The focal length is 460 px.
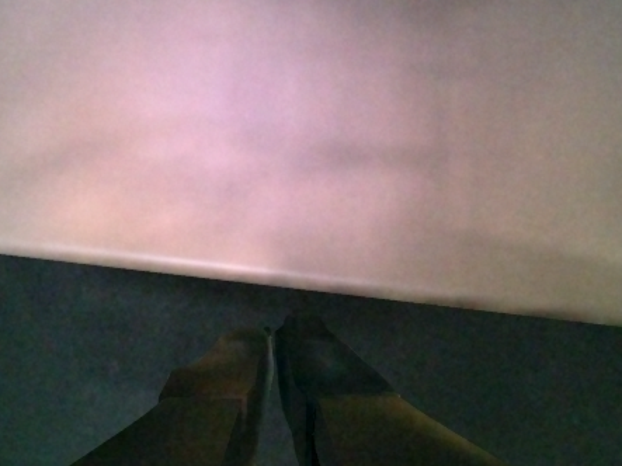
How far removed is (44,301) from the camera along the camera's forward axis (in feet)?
0.519

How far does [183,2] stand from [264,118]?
0.021m

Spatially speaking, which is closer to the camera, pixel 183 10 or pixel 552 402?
pixel 183 10

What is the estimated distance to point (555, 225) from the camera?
6.6 centimetres

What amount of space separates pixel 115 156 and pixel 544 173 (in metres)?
0.059

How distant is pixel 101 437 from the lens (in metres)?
0.156

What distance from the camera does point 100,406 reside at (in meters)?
0.157

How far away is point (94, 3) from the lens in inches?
2.43

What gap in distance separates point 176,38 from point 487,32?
1.74 inches

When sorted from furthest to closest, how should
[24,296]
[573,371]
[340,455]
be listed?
[573,371] > [24,296] > [340,455]

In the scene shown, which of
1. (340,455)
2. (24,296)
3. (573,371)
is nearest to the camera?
(340,455)

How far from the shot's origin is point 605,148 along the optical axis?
6.8cm

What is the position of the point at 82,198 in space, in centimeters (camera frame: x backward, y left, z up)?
(-5.9, 3.1, 0.5)

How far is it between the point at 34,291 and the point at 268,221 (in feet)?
0.452

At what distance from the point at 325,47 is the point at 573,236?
4.3cm

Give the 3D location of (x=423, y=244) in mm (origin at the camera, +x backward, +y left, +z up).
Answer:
(-64, -15, -2)

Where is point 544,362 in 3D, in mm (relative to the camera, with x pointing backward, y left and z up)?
(-177, -84, -48)

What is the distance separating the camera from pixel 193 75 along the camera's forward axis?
0.062 metres

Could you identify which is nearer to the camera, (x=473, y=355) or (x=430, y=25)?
(x=430, y=25)

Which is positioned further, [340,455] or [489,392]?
[489,392]

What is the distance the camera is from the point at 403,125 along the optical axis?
6.5 cm

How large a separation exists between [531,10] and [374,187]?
35 mm

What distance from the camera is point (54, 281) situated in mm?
159
